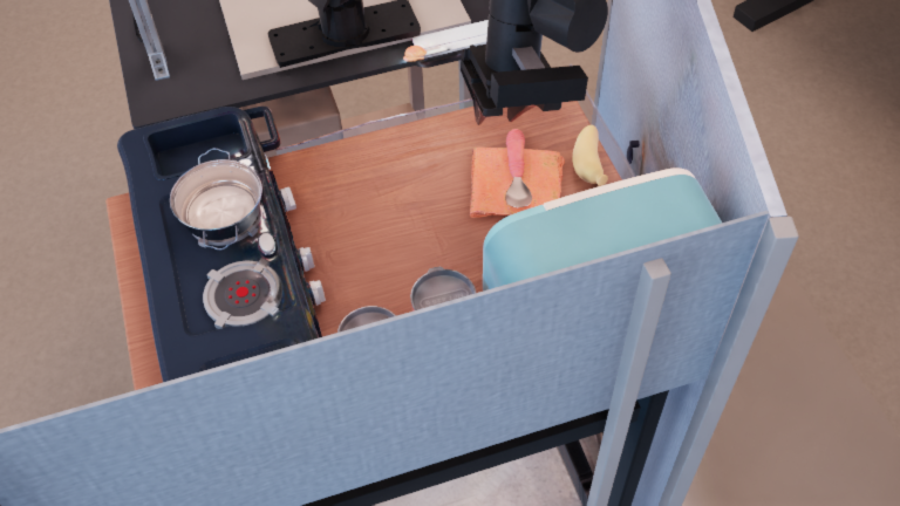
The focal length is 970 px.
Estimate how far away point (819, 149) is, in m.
2.149
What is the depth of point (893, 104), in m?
2.225
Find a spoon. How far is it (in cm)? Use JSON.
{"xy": [518, 199], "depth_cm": 113.8}
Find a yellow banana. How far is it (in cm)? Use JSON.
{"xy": [585, 165], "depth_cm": 114.0}
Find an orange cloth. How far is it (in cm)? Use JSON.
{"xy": [491, 191], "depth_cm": 114.7}
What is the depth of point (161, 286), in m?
1.031
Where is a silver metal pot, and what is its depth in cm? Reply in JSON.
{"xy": [230, 212], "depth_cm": 108.2}
